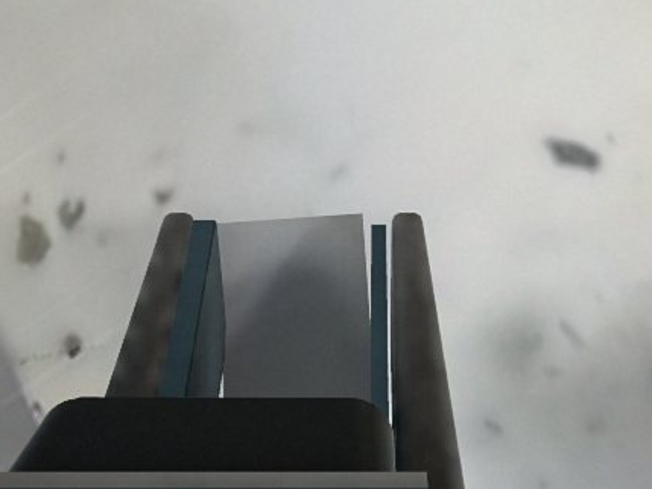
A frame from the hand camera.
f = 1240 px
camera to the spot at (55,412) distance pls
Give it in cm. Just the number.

8.3

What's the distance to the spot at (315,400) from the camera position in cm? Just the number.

8.3

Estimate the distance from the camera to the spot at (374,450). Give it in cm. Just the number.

7.6

